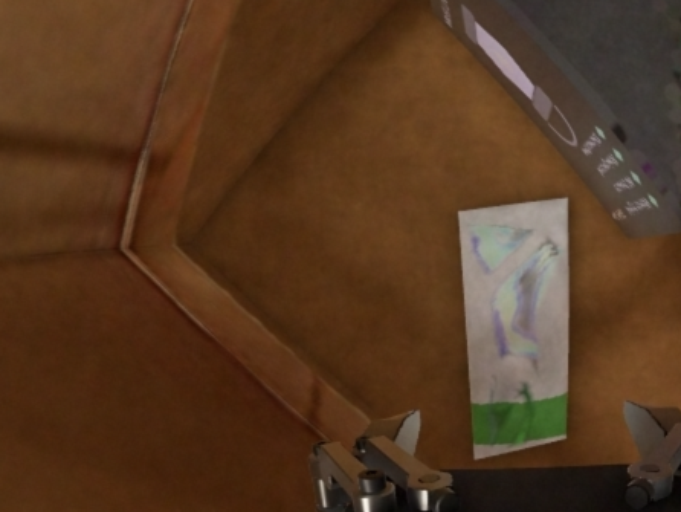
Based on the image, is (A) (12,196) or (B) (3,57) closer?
(B) (3,57)

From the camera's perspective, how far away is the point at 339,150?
335mm

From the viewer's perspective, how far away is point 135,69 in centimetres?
20.2

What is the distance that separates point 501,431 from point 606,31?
0.215 metres

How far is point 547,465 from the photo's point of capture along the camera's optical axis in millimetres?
305

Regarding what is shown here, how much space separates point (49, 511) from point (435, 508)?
0.341 feet

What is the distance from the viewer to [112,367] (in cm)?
20.2

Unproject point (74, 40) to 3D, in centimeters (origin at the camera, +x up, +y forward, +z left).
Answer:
(7.3, 16.5, 9.0)

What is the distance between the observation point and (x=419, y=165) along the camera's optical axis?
32.3cm

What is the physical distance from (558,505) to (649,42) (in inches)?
7.45

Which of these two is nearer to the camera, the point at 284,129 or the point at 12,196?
the point at 12,196

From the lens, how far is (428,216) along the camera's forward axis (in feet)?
1.056

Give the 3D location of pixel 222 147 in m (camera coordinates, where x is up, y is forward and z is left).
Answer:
(0.061, 0.306, 0.067)

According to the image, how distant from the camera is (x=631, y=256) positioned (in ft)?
0.951

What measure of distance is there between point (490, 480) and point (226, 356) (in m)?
0.173

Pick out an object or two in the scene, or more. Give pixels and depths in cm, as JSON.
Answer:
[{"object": "dark grey box", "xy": [622, 127], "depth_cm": 19.9}]

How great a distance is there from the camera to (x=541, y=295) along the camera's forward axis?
27.9 cm

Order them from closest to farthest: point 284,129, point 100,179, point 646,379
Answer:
point 100,179, point 646,379, point 284,129
